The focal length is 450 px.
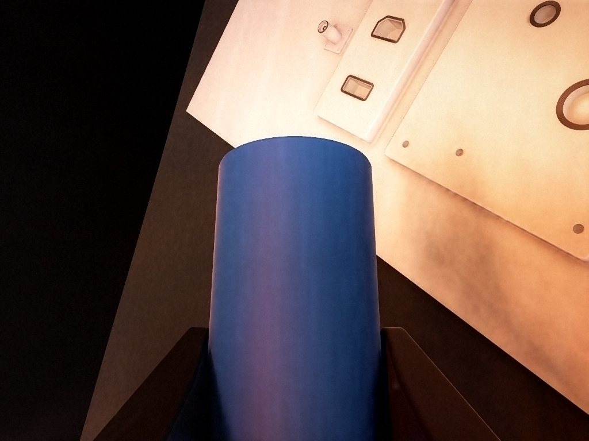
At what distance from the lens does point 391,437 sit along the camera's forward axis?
0.256 ft

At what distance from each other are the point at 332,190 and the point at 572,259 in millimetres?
147

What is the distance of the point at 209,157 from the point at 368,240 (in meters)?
0.314

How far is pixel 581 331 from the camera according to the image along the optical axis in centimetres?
17.3

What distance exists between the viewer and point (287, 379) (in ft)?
0.228

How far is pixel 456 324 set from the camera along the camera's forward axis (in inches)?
8.35

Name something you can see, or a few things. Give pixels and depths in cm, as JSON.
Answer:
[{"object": "large blue cylinder", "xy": [282, 374], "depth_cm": 7.0}]

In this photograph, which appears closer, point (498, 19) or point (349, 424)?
point (349, 424)

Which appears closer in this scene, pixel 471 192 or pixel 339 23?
pixel 471 192

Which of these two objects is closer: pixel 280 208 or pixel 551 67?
pixel 280 208

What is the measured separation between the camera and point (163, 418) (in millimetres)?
64

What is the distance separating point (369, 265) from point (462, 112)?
16.2 centimetres

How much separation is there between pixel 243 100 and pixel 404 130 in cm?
16.0

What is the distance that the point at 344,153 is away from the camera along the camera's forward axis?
0.084 m

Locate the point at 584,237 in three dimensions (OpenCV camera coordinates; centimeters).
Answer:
(11.1, 0.7, 17.1)

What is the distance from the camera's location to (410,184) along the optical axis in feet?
0.777

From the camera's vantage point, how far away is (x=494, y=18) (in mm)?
215

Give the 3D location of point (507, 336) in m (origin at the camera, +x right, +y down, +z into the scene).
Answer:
(0.090, 0.050, 0.190)
